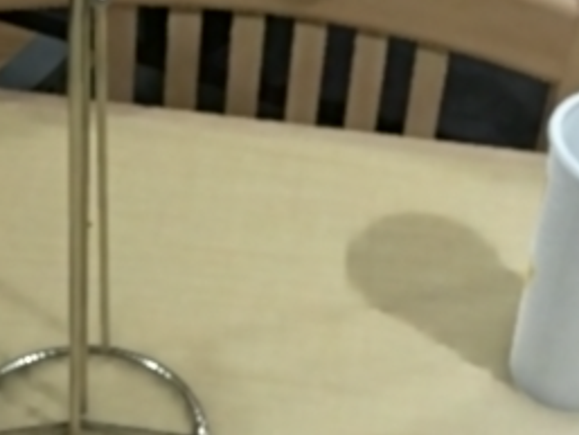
How far into the scene is the paper towel holder at (77, 93), counting from the camera, in centimetres? Answer in a sentence.
Answer: From where the picture was taken, the paper towel holder at (77, 93) is about 53.0 centimetres away.
Depth reading at the spot at (298, 325), in centimetres? Answer in a sentence.
Answer: In this image, the depth of the spot at (298, 325) is roughly 74.5 centimetres.
Can you estimate how far the spot at (343, 273) is from the paper towel holder at (77, 93), in centimetres? Answer in a sentence.
Answer: A string stretched from the paper towel holder at (77, 93) to the spot at (343, 273) would measure 29.1 centimetres.
What's the z-distance of the spot at (343, 273) from the camera, in centimetres? Answer in a sentence.
Answer: From the lens, the spot at (343, 273) is about 78.1 centimetres away.
What distance is there between the spot at (46, 143) and the spot at (210, 255), in centimetres? Answer in a sentence.
Answer: Measured point to point, the spot at (46, 143) and the spot at (210, 255) are 14.8 centimetres apart.
